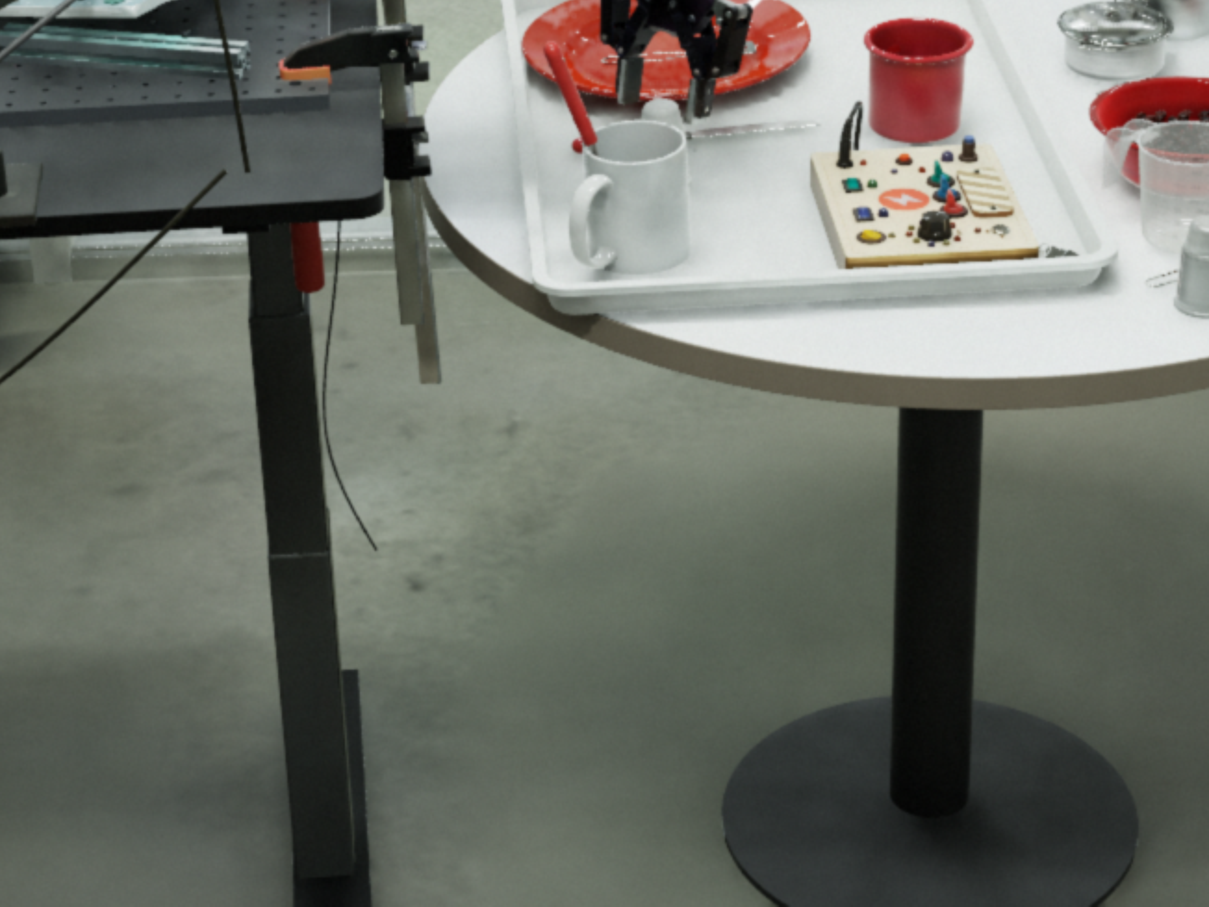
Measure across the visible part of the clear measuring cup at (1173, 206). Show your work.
True size ~ 10.9 cm
Opposite edges: (1172, 253), (1177, 120)
Size in the image = sqrt((1177 - 1172)**2 + (253 - 120)**2) = 133 px
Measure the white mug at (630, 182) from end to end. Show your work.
True size ~ 12.4 cm
Opposite edges: (630, 120), (630, 274)
Size in the image = 274 - 120 = 154 px
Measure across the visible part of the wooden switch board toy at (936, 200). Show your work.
True size ~ 15.6 cm
Opposite edges: (817, 208), (1016, 196)
Size in the image = sqrt((1016 - 817)**2 + (208 - 196)**2) = 199 px
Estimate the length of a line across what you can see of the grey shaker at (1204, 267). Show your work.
True size ~ 7.8 cm
Opposite edges: (1204, 215), (1204, 319)
Size in the image = 319 - 215 = 104 px
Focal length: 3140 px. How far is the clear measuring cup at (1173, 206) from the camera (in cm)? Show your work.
Depth = focal length * true size / size in the image = 3140 * 10.9 / 133 = 257.3 cm
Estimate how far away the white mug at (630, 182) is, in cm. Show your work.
Depth = focal length * true size / size in the image = 3140 * 12.4 / 154 = 252.8 cm
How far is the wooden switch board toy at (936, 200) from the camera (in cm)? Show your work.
Depth = focal length * true size / size in the image = 3140 * 15.6 / 199 = 246.2 cm
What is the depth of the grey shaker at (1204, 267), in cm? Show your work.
Depth = focal length * true size / size in the image = 3140 * 7.8 / 104 = 235.5 cm
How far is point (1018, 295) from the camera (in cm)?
239.8
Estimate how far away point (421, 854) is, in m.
3.012
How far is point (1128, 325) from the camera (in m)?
2.351
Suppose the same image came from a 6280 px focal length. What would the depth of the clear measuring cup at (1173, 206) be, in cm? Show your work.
Depth = focal length * true size / size in the image = 6280 * 10.9 / 133 = 514.7 cm
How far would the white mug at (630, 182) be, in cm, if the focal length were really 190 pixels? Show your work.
Depth = focal length * true size / size in the image = 190 * 12.4 / 154 = 15.3 cm
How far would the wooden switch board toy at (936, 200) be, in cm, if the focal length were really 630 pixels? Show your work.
Depth = focal length * true size / size in the image = 630 * 15.6 / 199 = 49.4 cm
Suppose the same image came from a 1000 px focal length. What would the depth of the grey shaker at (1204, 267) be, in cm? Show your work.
Depth = focal length * true size / size in the image = 1000 * 7.8 / 104 = 75.0 cm
